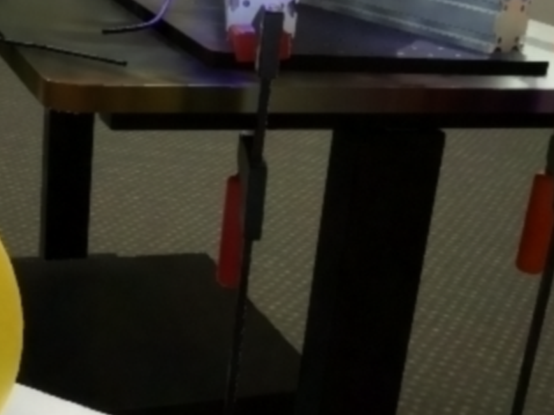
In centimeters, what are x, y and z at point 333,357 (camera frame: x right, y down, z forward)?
(4.8, 12.8, 90.7)

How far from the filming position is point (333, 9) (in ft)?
3.297

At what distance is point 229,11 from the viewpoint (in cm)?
79.8

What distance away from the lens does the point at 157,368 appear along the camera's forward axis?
1388 millimetres

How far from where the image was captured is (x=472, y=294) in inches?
91.59

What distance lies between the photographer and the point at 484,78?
841mm

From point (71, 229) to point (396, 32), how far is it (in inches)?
43.67

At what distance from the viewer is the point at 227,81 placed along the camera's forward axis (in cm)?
73.0

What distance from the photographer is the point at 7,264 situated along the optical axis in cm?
17.9

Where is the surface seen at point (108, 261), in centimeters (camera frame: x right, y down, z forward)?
(-27.2, 8.6, 171.3)

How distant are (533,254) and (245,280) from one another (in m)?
0.311

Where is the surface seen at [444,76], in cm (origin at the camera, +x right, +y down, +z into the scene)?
(12.7, -10.0, 83.0)

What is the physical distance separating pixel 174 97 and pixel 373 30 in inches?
10.83

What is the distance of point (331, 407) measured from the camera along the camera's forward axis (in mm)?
924

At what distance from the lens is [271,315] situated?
82.61 inches
